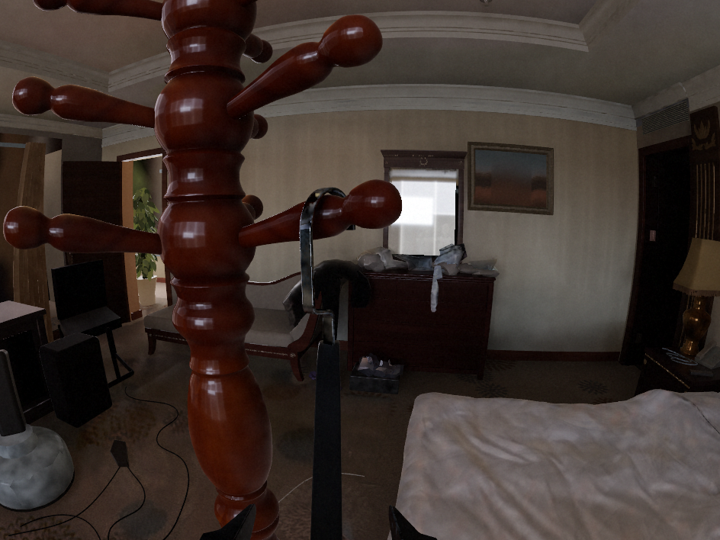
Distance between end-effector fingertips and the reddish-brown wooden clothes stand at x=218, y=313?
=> The straight-line distance between the gripper tips and the reddish-brown wooden clothes stand is 15.5 centimetres.
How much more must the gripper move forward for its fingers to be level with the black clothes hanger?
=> The forward offset of the black clothes hanger from the gripper's fingertips along the gripper's axis is 0.6 centimetres.
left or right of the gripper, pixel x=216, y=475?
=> The side of the gripper that pixel x=216, y=475 is on is the left.
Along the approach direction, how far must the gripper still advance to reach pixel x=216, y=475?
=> In the pointing direction, the distance still to close between the jaws and pixel x=216, y=475 is 13.4 centimetres.
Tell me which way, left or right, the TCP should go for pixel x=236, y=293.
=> For alignment with pixel x=236, y=293, the direction of travel is left.
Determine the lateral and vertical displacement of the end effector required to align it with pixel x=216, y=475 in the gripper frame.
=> The alignment correction needed for pixel x=216, y=475 in the gripper frame is 9.7 centimetres to the left and 7.0 centimetres down.
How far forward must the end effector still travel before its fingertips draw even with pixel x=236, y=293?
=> Projected onto the approach axis, the distance from the fingertips to pixel x=236, y=293 comes to 12.1 centimetres.
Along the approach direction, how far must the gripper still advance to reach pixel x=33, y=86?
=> The approach depth from the fingertips to pixel x=33, y=86 is about 2.5 centimetres.
